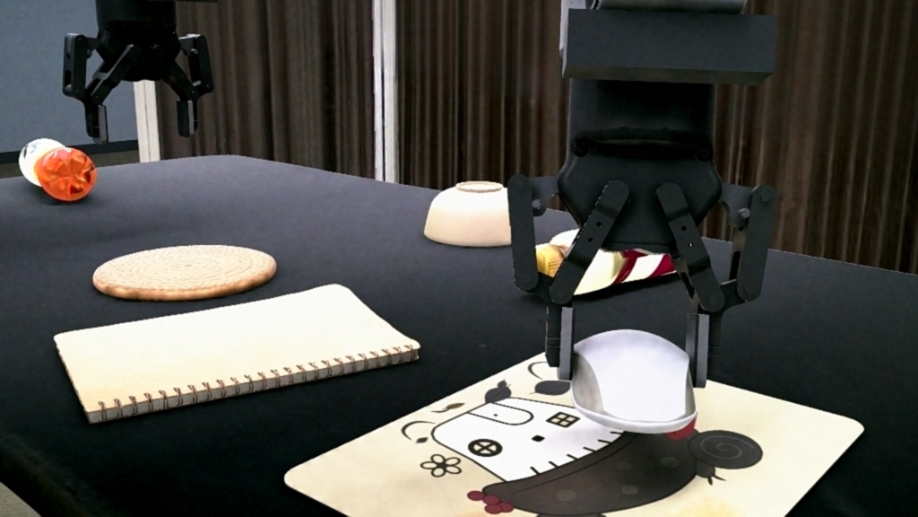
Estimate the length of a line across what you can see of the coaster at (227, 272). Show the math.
Real size ≈ 15.2 cm
Opposite edges: (93, 278), (275, 267)
Size in the image = √((275 - 93)² + (278 - 267)²) = 182 px
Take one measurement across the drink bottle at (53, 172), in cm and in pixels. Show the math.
Real size ≈ 6.0 cm
Opposite edges: (44, 188), (70, 148)
Size in the image = √((70 - 44)² + (188 - 148)²) = 48 px
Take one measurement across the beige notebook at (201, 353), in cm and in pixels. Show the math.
Real size ≈ 21.3 cm
Opposite edges: (70, 379), (381, 318)
Size in the image = √((381 - 70)² + (379 - 318)²) = 317 px
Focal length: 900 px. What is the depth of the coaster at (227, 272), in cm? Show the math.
Distance = focal length · real size / size in the image = 900 · 15.2 / 182 = 75.2 cm
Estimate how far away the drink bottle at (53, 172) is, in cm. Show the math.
Distance = focal length · real size / size in the image = 900 · 6.0 / 48 = 112.5 cm
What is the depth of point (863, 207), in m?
1.351
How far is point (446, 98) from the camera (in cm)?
174.8
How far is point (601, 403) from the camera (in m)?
0.426
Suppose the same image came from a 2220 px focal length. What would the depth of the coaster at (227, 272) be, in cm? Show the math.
Distance = focal length · real size / size in the image = 2220 · 15.2 / 182 = 185.4 cm
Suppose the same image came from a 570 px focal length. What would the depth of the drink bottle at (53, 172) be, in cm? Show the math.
Distance = focal length · real size / size in the image = 570 · 6.0 / 48 = 71.2 cm
